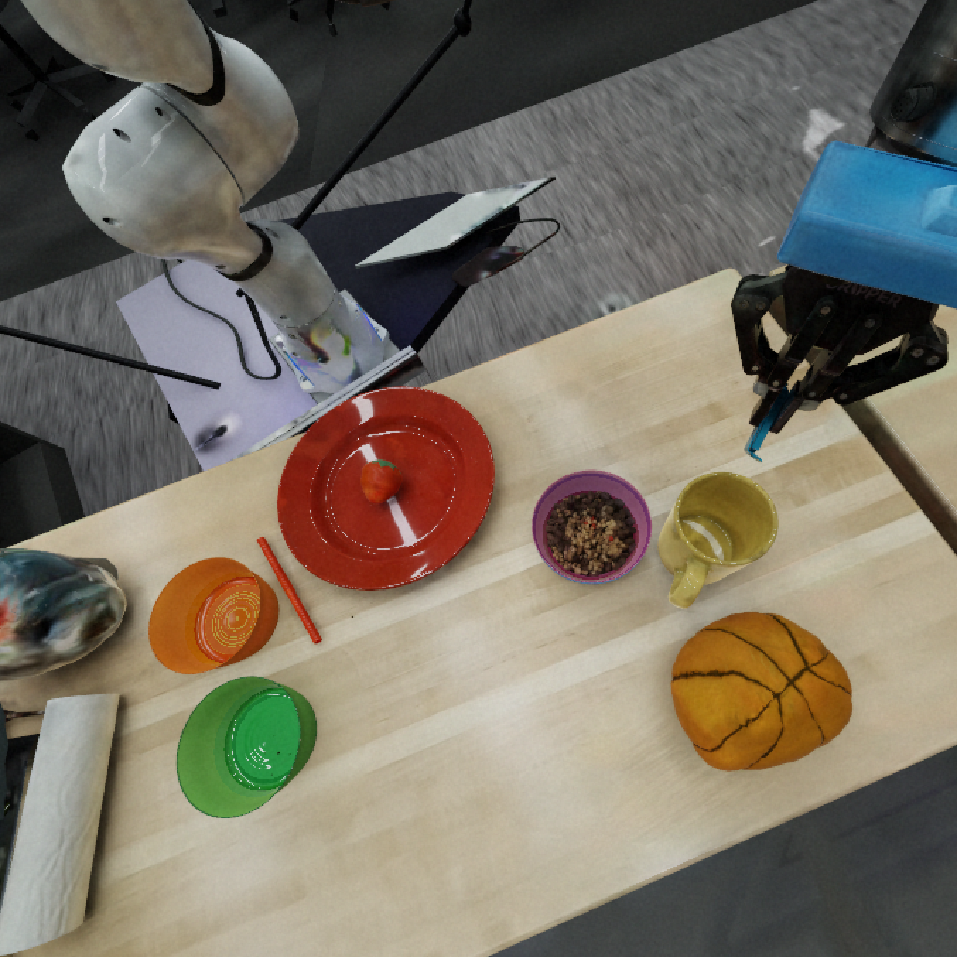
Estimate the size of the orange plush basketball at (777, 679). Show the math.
Real size ~ 13.6 cm
Opposite edges: (681, 728), (833, 652)
Apparent size = sqrt((833 - 681)**2 + (728 - 652)**2) = 170 px
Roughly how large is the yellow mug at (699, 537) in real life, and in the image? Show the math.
Real size ~ 11.8 cm
Opposite edges: (663, 563), (766, 491)
Apparent size = sqrt((766 - 663)**2 + (563 - 491)**2) = 126 px
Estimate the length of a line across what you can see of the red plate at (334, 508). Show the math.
Real size ~ 25.9 cm
Opposite edges: (284, 539), (487, 438)
Apparent size = sqrt((487 - 284)**2 + (539 - 438)**2) = 227 px
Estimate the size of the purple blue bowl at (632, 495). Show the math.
Real size ~ 12.1 cm
Opposite edges: (531, 525), (651, 525)
Apparent size = 651 - 531 = 120 px
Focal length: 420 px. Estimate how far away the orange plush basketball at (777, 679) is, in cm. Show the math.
Distance = focal length * real size / apparent size = 420 * 13.6 / 170 = 33.6 cm
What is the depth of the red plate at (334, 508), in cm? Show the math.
Distance = focal length * real size / apparent size = 420 * 25.9 / 227 = 47.9 cm
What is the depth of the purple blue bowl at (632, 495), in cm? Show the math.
Distance = focal length * real size / apparent size = 420 * 12.1 / 120 = 42.4 cm
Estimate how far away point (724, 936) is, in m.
1.118
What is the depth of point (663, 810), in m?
0.391
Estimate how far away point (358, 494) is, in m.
0.514
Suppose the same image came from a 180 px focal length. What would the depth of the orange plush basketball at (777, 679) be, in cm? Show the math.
Distance = focal length * real size / apparent size = 180 * 13.6 / 170 = 14.4 cm
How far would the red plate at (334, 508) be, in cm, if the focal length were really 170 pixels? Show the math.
Distance = focal length * real size / apparent size = 170 * 25.9 / 227 = 19.4 cm
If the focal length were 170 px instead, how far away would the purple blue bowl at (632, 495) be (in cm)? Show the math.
Distance = focal length * real size / apparent size = 170 * 12.1 / 120 = 17.1 cm
